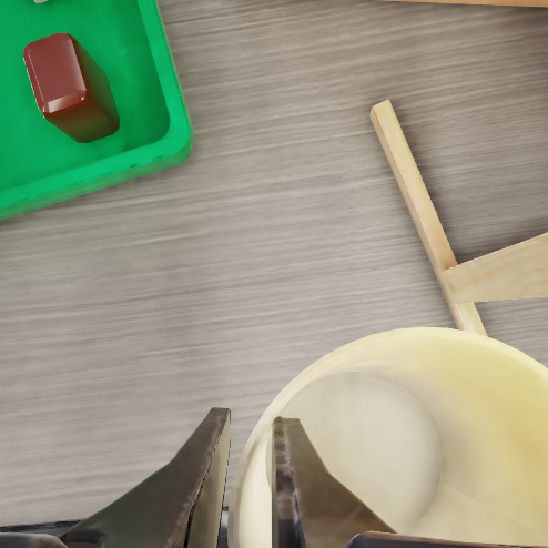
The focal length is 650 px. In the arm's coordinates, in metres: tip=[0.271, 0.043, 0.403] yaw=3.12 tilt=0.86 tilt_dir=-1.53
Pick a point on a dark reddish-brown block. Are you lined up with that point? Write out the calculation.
Dark reddish-brown block: at (83, 101)
Spot straight below the gripper: (310, 355)
Offset right in the picture ≈ -0.151 m
Offset up in the picture ≈ 0.157 m
Picture right, in the arm's axes = (cos(yaw), sin(yaw)) = (cos(3.12), sin(3.12)) = (-1.000, 0.022)
Picture up, in the arm's axes = (-sin(yaw), cos(yaw)) = (-0.022, -1.000)
Move = offset right × picture right + offset up × picture up = -0.151 × (-1.000, 0.022) + 0.157 × (-0.022, -1.000) = (0.148, -0.160) m
Target = tip + move = (0.271, 0.043) + (0.148, -0.160) = (0.419, -0.117) m
Distance to move = √(0.148² + (-0.160)²) = 0.218 m
Lined up (within 0.02 m)? 0.218 ≥ 0.02, so no
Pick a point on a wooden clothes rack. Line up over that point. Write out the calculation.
Wooden clothes rack: at (510, 272)
Spot straight below the gripper: (310, 355)
Offset right in the picture ≈ 0.094 m
Offset up in the picture ≈ 0.049 m
Picture right, in the arm's axes = (cos(yaw), sin(yaw)) = (cos(3.12), sin(3.12)) = (-1.000, 0.022)
Picture up, in the arm's axes = (-sin(yaw), cos(yaw)) = (-0.022, -1.000)
Move = offset right × picture right + offset up × picture up = 0.094 × (-1.000, 0.022) + 0.049 × (-0.022, -1.000) = (-0.095, -0.047) m
Target = tip + move = (0.271, 0.043) + (-0.095, -0.047) = (0.176, -0.004) m
Distance to move = √((-0.095)² + (-0.047)²) = 0.106 m
Lined up before the move (within 0.02 m)? 0.106 ≥ 0.02, so no
